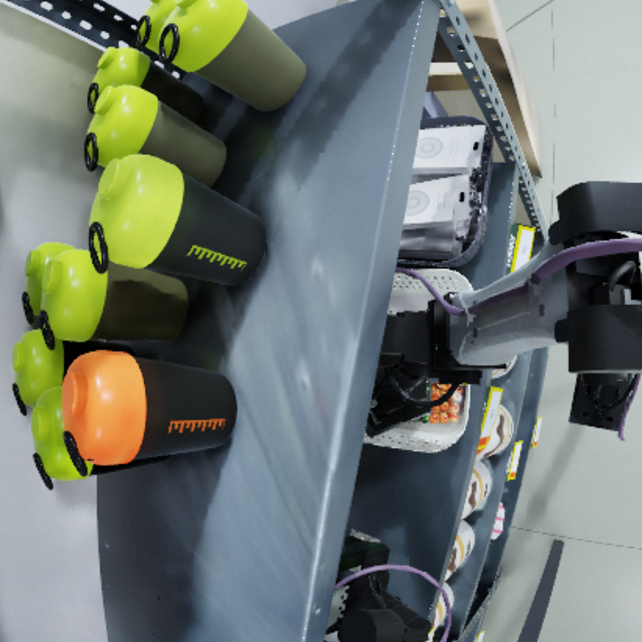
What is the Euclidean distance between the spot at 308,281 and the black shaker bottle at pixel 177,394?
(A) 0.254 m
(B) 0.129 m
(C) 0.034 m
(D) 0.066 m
B
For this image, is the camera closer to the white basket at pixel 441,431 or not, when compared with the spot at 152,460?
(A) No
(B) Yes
A
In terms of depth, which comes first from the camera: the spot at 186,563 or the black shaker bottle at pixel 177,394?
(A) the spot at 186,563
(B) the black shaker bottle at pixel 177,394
B
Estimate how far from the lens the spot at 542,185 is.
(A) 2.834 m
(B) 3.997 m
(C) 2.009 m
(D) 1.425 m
D
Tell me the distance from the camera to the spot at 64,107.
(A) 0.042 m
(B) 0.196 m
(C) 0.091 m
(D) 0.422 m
D
